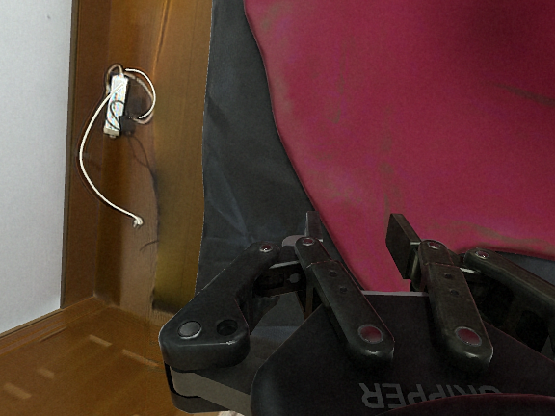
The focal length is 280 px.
Q: Taking 0.051 m as the threshold, is point (254, 372) beyond it from the camera?
A: yes
Q: Give me the range from the camera to point (439, 305). Use m.
A: around 0.078 m
Q: Say which is nearer to the lens: point (400, 149) or point (307, 256).
A: point (307, 256)
Q: Figure out whether point (521, 133) or point (292, 87) is nearer the camera.
A: point (521, 133)
Q: Let me know whether point (544, 91) is farther from the camera than 0.5 m.
A: no
Q: How far is point (521, 133) away from point (307, 256)? Use m.
A: around 0.283 m
